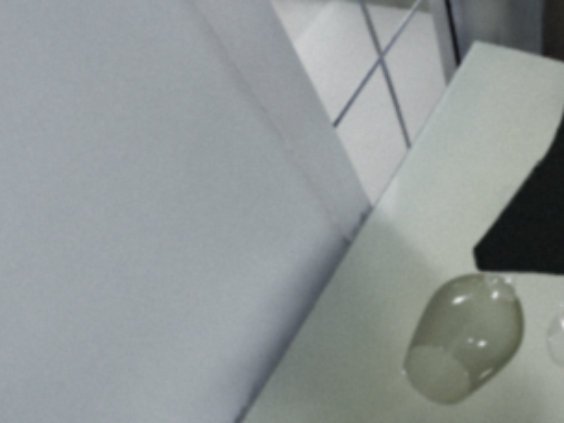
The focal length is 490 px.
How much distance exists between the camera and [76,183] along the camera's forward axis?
31.6 centimetres

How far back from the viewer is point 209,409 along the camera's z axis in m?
0.52

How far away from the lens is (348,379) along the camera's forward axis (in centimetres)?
53.1

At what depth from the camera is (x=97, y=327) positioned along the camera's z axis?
1.197 ft

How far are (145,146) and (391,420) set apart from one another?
0.38 meters

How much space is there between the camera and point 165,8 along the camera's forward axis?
12.68 inches

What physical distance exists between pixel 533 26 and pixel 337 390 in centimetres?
148.4

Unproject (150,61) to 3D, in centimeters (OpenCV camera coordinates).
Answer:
(-9.4, -10.7, 33.0)

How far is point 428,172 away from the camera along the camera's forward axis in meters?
0.63

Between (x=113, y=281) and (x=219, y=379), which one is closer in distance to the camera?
(x=113, y=281)

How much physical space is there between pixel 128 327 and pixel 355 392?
27.1cm

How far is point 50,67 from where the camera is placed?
27.3 centimetres

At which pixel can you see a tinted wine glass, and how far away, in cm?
[463, 348], 23.2 cm

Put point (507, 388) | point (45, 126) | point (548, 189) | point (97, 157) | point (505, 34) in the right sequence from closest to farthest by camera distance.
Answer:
point (548, 189) → point (45, 126) → point (97, 157) → point (507, 388) → point (505, 34)

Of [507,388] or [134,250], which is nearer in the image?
[134,250]

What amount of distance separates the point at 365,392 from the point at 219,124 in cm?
33.1

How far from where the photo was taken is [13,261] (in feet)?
0.96

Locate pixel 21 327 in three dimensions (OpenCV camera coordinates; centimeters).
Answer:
(-18.7, 7.7, 30.8)
